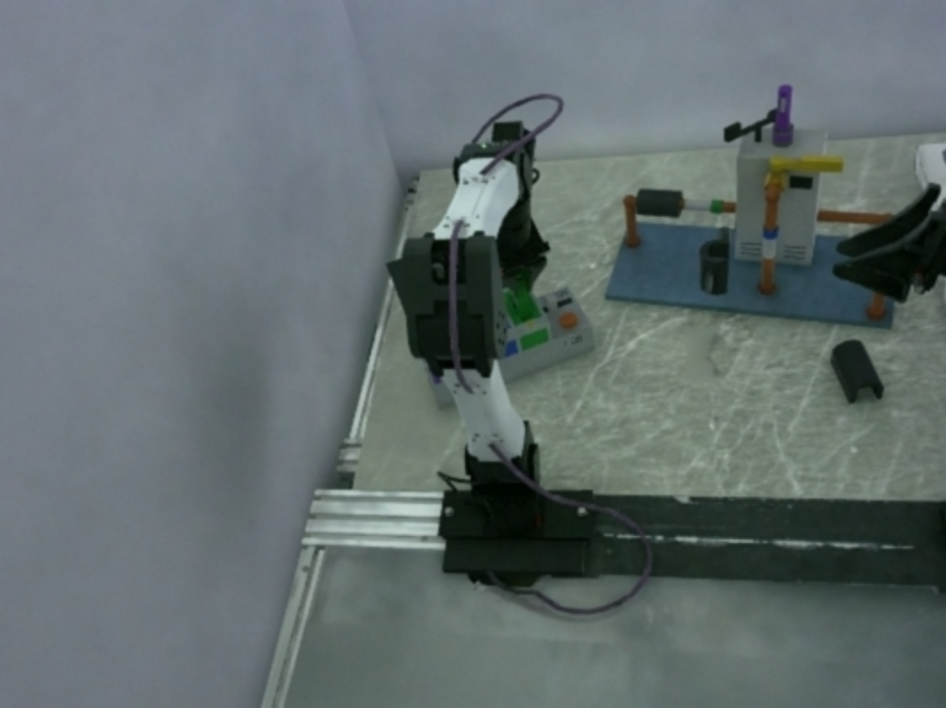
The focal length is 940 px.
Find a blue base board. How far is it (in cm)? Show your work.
Pixel: (790, 286)
Opposite edges: (748, 313), (769, 111)
Size in the image = sqrt((769 - 748)**2 + (313 - 111)**2) = 203 px
Real size ~ 28.8 cm
Depth = focal length * real size / size in the image = 940 * 28.8 / 203 = 133.4 cm
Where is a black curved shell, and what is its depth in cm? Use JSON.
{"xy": [861, 375], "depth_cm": 123.2}
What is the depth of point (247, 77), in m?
1.190
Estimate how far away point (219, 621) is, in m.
1.069
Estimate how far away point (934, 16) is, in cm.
140.4
